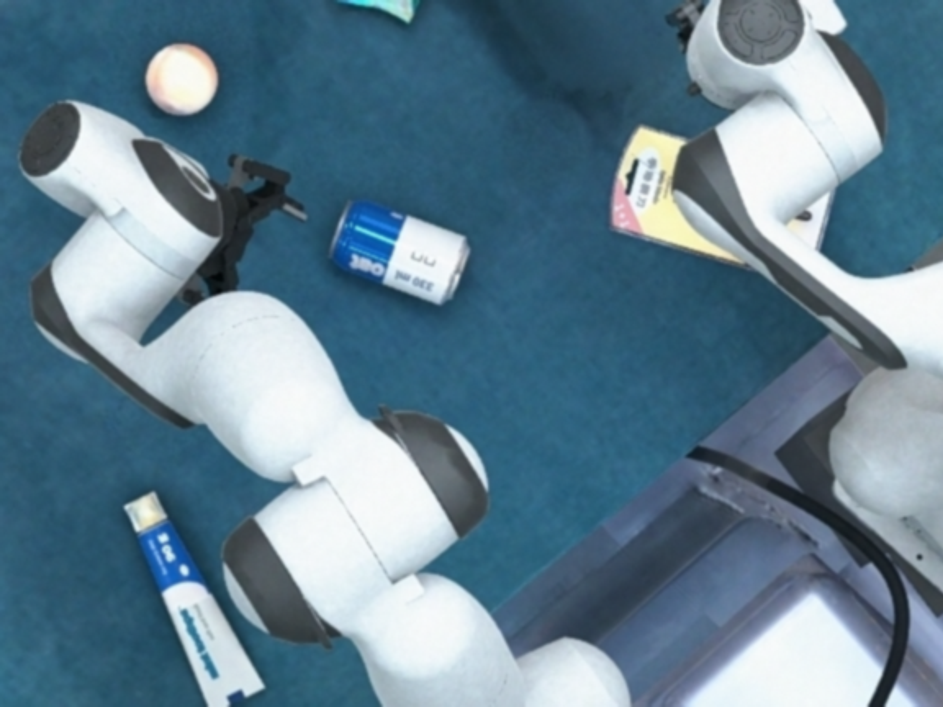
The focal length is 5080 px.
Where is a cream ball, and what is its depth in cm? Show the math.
Position in the image: (167, 79)
Edge pixels: (146, 79), (217, 79)
Size in pixels = 217 - 146 = 71 px
True size ~ 6.4 cm
Depth = focal length * true size / size in pixels = 5080 * 6.4 / 71 = 457.9 cm
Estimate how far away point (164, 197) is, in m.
4.18
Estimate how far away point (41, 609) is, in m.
4.53
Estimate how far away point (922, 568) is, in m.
4.58
